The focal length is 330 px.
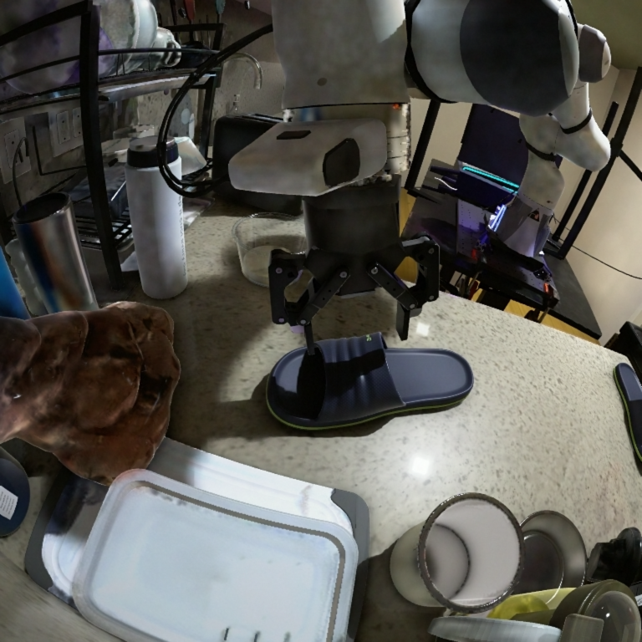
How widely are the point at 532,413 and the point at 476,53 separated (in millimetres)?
459

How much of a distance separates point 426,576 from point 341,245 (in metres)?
0.248

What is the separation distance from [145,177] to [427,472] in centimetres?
45.8

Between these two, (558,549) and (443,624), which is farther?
(558,549)

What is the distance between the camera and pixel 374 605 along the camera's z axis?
21.3 cm

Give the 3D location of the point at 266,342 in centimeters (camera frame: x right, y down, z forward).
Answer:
(-7.1, 2.8, 42.0)

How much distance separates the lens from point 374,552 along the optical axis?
252 mm

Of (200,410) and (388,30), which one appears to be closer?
(388,30)

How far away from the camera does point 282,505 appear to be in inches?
10.55

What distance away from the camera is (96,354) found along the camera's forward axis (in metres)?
0.261

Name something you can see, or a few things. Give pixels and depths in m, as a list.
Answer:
- dish rack [89,92]: 0.229 m
- navy slipper [354,372]: 0.328 m
- reddish-brown bag [63,395]: 0.223 m
- cup [453,573]: 0.238 m
- white bottle [161,257]: 0.393 m
- steel tumbler [68,277]: 0.279 m

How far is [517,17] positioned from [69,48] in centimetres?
44.5

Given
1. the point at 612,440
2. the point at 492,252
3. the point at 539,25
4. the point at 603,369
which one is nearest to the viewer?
the point at 539,25

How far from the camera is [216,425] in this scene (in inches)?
12.69

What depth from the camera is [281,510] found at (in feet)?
0.868

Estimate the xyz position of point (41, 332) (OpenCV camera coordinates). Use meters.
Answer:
(-0.252, 0.010, 0.220)

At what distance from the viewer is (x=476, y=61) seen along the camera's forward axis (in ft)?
0.451

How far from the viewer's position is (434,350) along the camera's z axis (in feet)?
1.415
